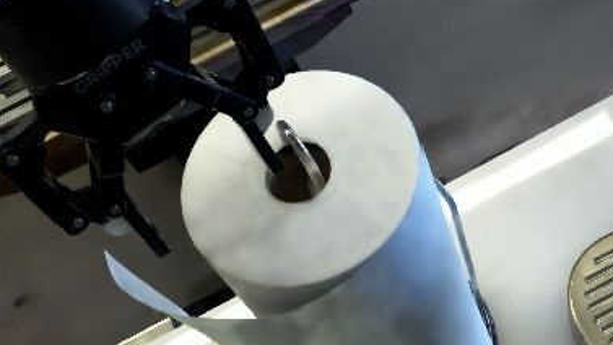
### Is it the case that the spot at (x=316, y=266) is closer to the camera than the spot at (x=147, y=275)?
Yes.

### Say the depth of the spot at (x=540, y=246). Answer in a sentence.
The camera's distance to the spot at (x=540, y=246) comes out to 819 mm.

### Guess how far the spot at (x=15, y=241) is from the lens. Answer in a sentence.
From the lens, the spot at (x=15, y=241) is about 2078 mm away.

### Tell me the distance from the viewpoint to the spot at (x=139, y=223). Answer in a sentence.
The z-distance from the camera to the spot at (x=139, y=223) is 474 mm.

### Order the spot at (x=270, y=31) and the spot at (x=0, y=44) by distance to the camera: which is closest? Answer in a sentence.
Weighing the spot at (x=270, y=31) against the spot at (x=0, y=44) for camera distance, the nearer is the spot at (x=0, y=44).

